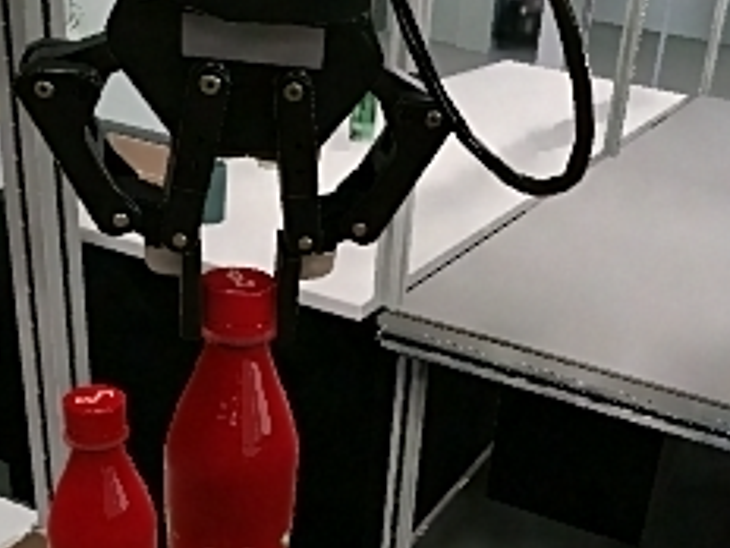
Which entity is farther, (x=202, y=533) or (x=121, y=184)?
(x=202, y=533)

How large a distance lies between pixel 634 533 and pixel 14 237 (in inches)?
58.32

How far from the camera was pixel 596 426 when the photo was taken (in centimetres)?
193.2

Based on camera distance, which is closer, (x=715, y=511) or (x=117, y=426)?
(x=117, y=426)

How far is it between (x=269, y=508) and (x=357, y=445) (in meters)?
1.382

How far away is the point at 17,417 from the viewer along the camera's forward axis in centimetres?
216.6

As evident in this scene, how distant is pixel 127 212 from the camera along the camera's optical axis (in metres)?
0.339

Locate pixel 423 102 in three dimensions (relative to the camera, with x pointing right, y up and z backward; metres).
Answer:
(0.020, 0.056, -0.333)

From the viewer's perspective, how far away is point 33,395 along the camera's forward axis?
3.056 ft

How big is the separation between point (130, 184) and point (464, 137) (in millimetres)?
118

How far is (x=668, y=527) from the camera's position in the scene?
6.681ft

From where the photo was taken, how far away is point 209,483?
376 millimetres

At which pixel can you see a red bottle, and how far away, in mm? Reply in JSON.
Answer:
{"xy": [231, 310], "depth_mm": 364}

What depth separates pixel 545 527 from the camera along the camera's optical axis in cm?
201.8

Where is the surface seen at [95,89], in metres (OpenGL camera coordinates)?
(-0.079, 0.054, -0.316)

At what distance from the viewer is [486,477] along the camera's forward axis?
2.189 m

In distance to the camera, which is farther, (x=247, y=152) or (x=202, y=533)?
(x=202, y=533)

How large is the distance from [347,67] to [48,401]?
26.87 inches
